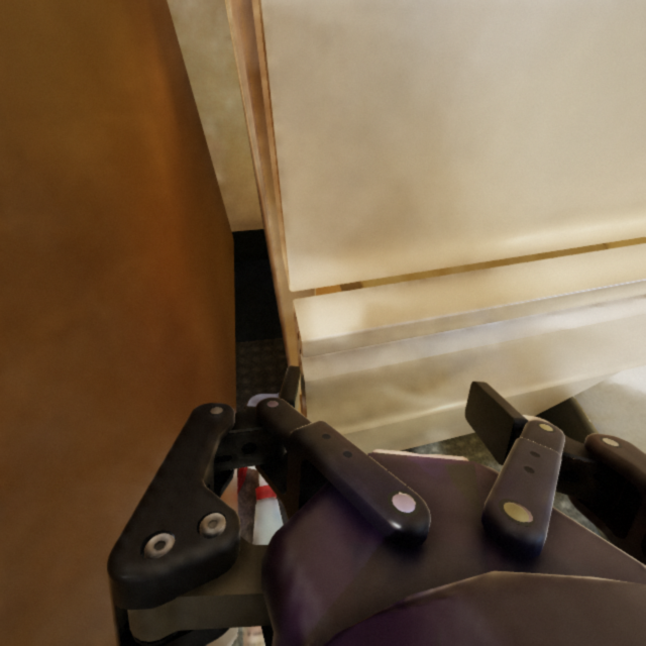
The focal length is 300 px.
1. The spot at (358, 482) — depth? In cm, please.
The spot at (358, 482) sits about 7.1 centimeters away.
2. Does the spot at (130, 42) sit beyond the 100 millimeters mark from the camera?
yep
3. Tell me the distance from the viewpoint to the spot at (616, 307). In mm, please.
Approximately 151 millimeters.
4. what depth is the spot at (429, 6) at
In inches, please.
I'd say 2.1 inches.
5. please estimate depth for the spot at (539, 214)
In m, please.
Estimated at 0.105 meters.
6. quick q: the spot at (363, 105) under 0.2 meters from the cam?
yep
